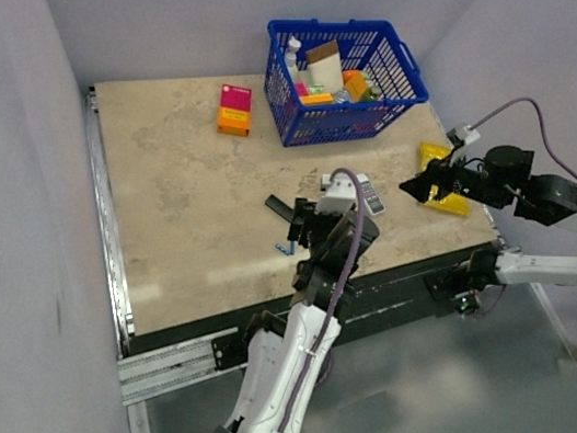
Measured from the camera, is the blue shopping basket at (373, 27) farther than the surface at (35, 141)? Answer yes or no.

Yes.

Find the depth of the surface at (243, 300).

758 mm.

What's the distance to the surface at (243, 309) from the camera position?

762 mm.

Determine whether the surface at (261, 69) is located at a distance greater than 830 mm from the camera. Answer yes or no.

Yes.

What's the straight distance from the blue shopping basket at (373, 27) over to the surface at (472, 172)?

564 mm.

